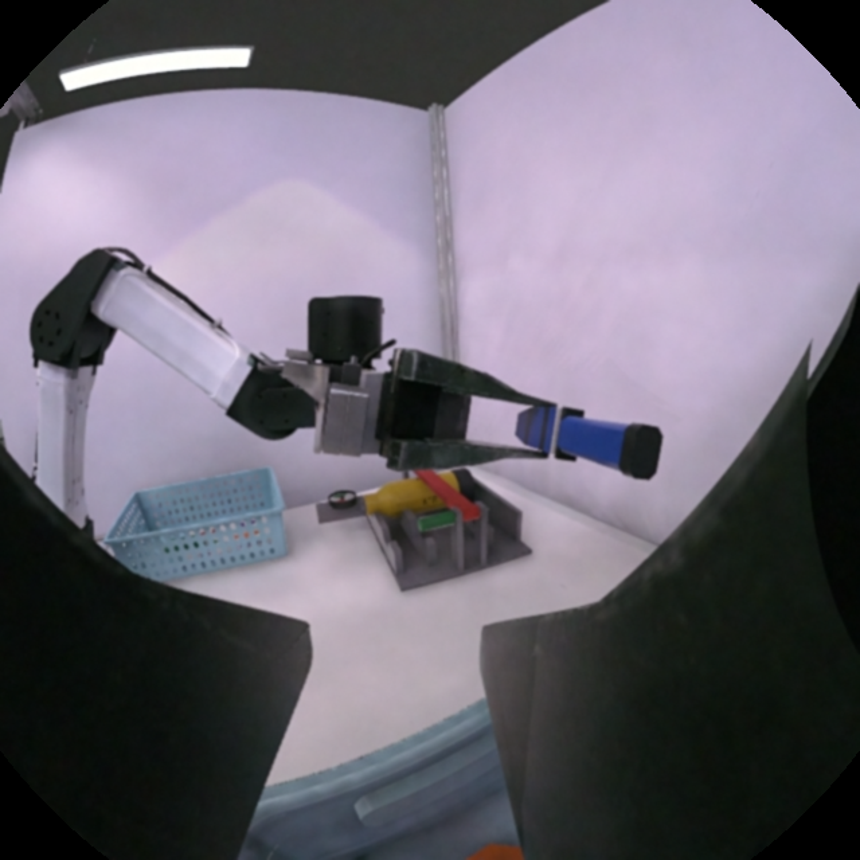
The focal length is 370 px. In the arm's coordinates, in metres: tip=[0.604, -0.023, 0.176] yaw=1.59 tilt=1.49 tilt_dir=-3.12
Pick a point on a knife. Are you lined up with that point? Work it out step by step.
Knife: pixel (636, 462)
Spot straight below the gripper: (437, 840)
Error right in the image ≈ 0.103 m
Error up in the image ≈ 0.081 m
Image right, in the arm's axes = (cos(yaw), sin(yaw)) = (cos(1.59), sin(1.59)) = (-0.019, 1.000)
Image up, in the arm's axes = (-sin(yaw), cos(yaw)) = (-1.000, -0.019)
Move = error right × image right + error up × image up = 0.103 × (-0.019, 1.000) + 0.081 × (-1.000, -0.019) = (-0.083, 0.101) m
Target = tip + move = (0.604, -0.023) + (-0.083, 0.101) = (0.521, 0.078) m
Length of the move = √((-0.083)² + 0.101²) = 0.131 m
Lined up (within 0.02 m)? 0.131 ≥ 0.02, so no
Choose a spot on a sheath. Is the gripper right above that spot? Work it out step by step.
Sheath: pixel (539, 432)
Spot straight below the gripper: (437, 840)
Error right in the image ≈ 0.090 m
Error up in the image ≈ 0.199 m
Image right, in the arm's axes = (cos(yaw), sin(yaw)) = (cos(1.59), sin(1.59)) = (-0.019, 1.000)
Image up, in the arm's axes = (-sin(yaw), cos(yaw)) = (-1.000, -0.019)
Move = error right × image right + error up × image up = 0.090 × (-0.019, 1.000) + 0.199 × (-1.000, -0.019) = (-0.201, 0.086) m
Target = tip + move = (0.604, -0.023) + (-0.201, 0.086) = (0.403, 0.063) m
Length of the move = √((-0.201)² + 0.086²) = 0.219 m
Lined up (within 0.02 m)? 0.219 ≥ 0.02, so no
